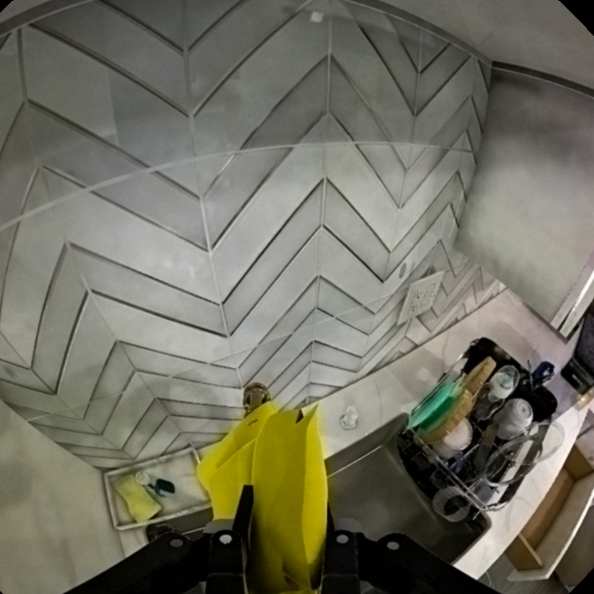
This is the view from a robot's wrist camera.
* **d_depth(the yellow sponge near <141, 507>, pixel <8, 231>) (millimeters):** 251
* **d_depth(pixel <345, 149>, pixel <141, 50>) (millimeters):** 160
* **d_depth(the clear bottle near <491, 400>, pixel <198, 81>) (millimeters):** 326
* **d_depth(pixel <430, 192>, pixel <203, 276>) (millimeters):** 103
